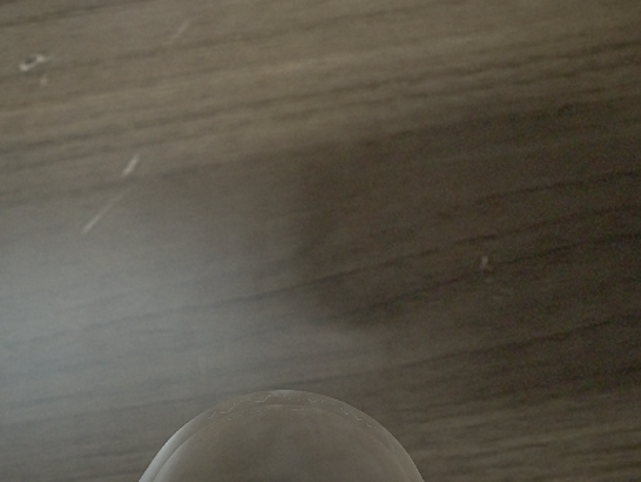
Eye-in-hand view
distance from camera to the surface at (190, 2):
17 cm
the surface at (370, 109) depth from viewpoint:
18 cm
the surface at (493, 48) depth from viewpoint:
18 cm
